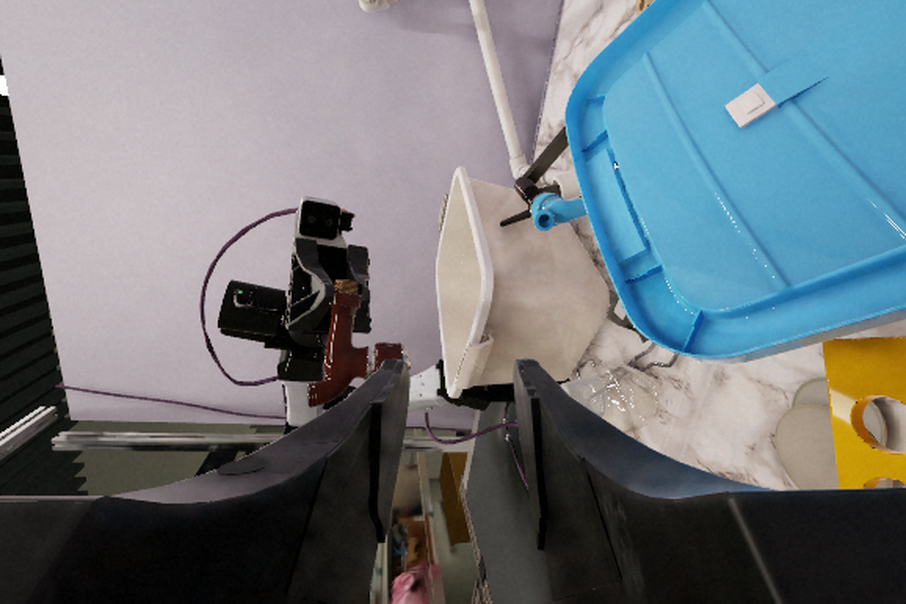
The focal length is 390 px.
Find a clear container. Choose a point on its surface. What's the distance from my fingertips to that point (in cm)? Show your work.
Where the fingertips would meet: pixel (460, 351), depth ~ 13.9 cm
Clear container: pixel (626, 414), depth ~ 37.4 cm
Ahead = object depth - fingertip depth = 37.4 - 13.9 = 23.5 cm
Right of the fingertips ~ 14.8 cm
Down from the fingertips ~ 9.9 cm
Straight-line distance = sqrt(ahead**2 + right**2 + down**2) = sqrt(23.5**2 + 14.8**2 + 9.9**2) = 29.5 cm
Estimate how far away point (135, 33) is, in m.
0.666
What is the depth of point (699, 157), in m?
0.206
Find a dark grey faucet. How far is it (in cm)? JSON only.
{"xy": [527, 193], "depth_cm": 54.2}
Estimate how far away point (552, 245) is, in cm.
53.8
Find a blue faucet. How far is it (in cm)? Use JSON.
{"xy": [554, 209], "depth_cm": 39.9}
